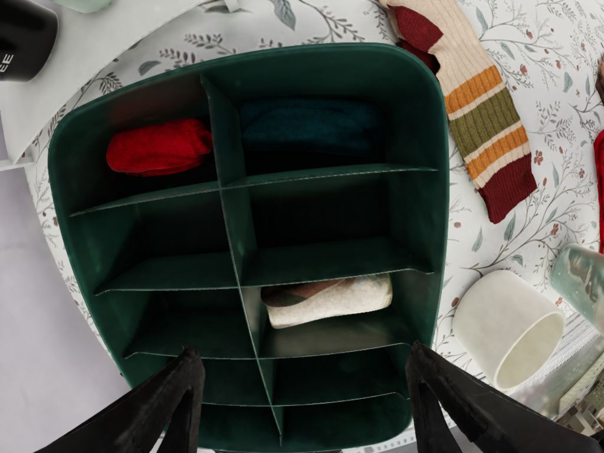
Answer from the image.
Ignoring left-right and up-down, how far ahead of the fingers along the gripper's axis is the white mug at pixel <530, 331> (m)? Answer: 0.071 m
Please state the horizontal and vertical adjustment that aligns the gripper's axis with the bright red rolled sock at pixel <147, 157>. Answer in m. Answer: left by 0.099 m; up by 0.067 m
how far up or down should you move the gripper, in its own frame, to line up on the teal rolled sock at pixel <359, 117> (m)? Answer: up by 0.086 m
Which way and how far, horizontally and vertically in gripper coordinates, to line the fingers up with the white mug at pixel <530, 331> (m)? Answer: right by 0.253 m; down by 0.102 m
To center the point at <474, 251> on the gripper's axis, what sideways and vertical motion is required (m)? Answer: right by 0.171 m; down by 0.026 m
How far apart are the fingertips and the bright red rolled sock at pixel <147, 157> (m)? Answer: 0.153 m
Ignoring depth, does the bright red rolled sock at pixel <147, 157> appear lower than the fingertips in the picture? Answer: no
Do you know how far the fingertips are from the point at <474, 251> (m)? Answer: 0.216 m
